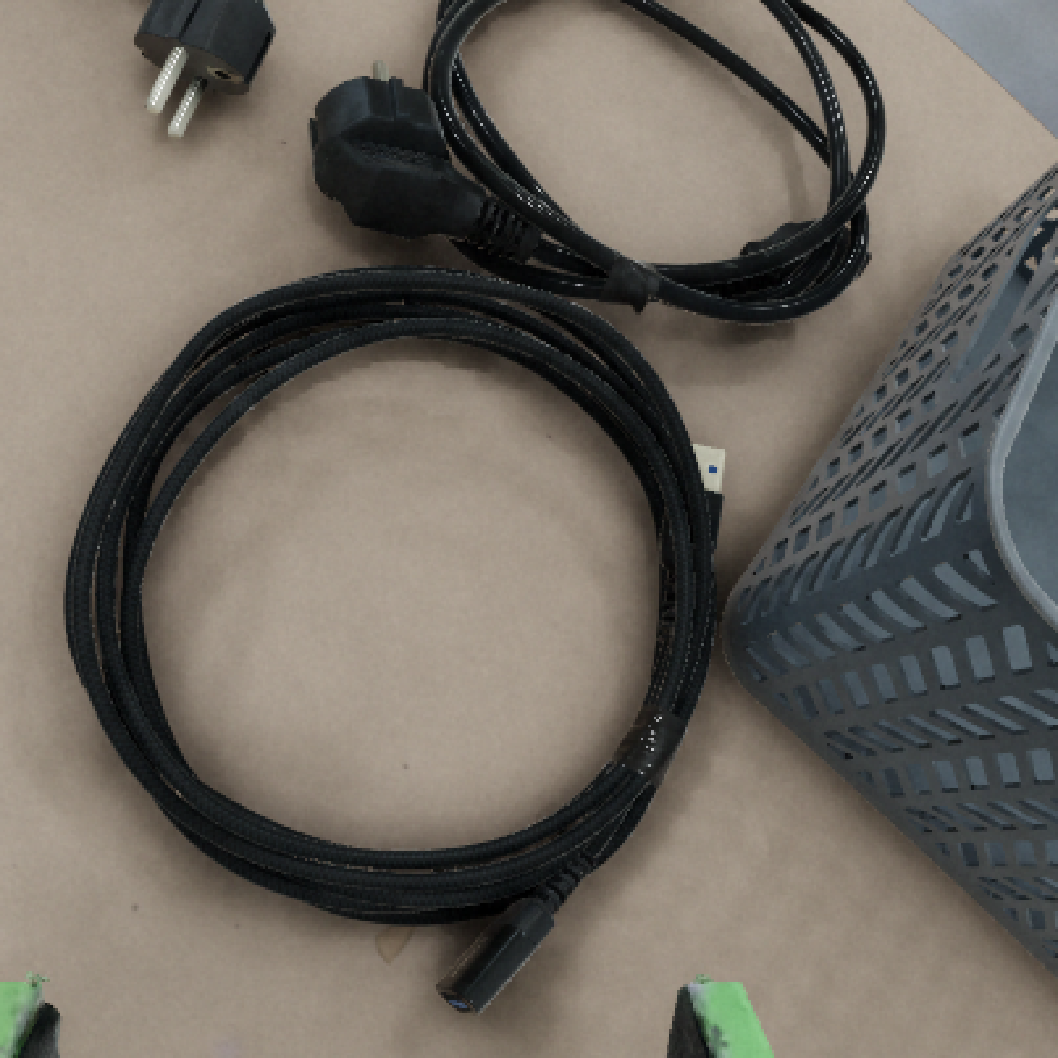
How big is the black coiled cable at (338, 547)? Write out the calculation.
Actual size ≈ 15.6 cm
Opposite edges: (128, 419), (677, 754)
Apparent size = √((677 - 128)² + (754 - 419)²) = 643 px
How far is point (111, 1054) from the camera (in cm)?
23.1
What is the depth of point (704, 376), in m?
0.322
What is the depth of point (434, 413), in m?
0.297
